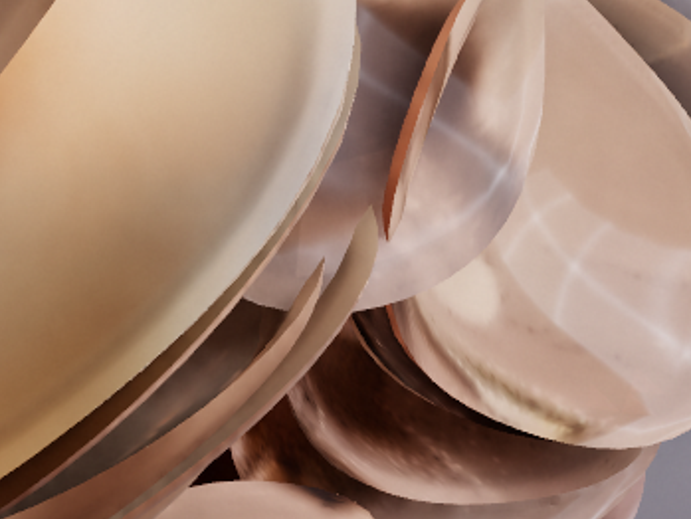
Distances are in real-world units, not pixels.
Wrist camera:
How far is it from the spot at pixel (587,518) over to the spot at pixel (317,54)? Roughly 19.0 cm.
What is the distance between the camera and the spot at pixel (587,518)? Its depth is about 30.8 cm.
Guess how far the spot at pixel (4,331) is from the lens. 17.4 cm, roughly.
Estimate the real-world distance between the spot at pixel (244,502) and the spot at pixel (4,331). I'd say 8.5 cm.
Are the camera and the spot at pixel (244,502) less than 49 cm apart? Reply YES or NO. YES
Please give distance of the spot at pixel (42,456) from the spot at pixel (492,375). Close to 11.6 cm.
Find the depth of the spot at pixel (317,54). Somewhere near 15.6 cm.
Is it more than 10 cm from the camera to the spot at pixel (492,375)? Reply YES or NO. YES
